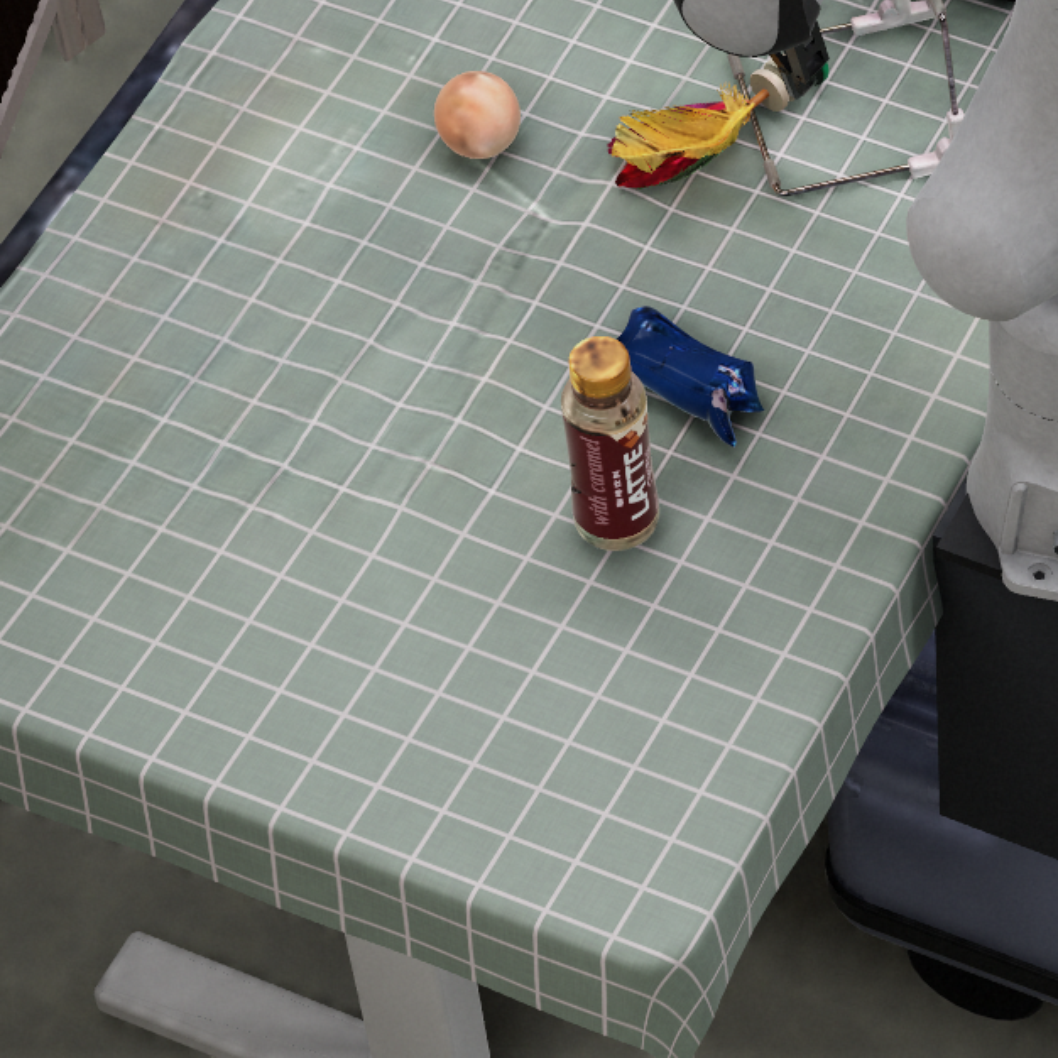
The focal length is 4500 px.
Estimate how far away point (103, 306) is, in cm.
315.0
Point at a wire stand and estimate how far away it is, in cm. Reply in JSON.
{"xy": [901, 16], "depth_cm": 328.8}
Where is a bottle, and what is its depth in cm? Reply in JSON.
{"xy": [621, 458], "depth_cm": 292.6}
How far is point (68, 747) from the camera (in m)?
2.919
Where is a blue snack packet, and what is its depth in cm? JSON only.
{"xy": [695, 389], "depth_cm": 304.7}
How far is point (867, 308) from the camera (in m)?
3.130
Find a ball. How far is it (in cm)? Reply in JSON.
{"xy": [480, 124], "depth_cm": 318.6}
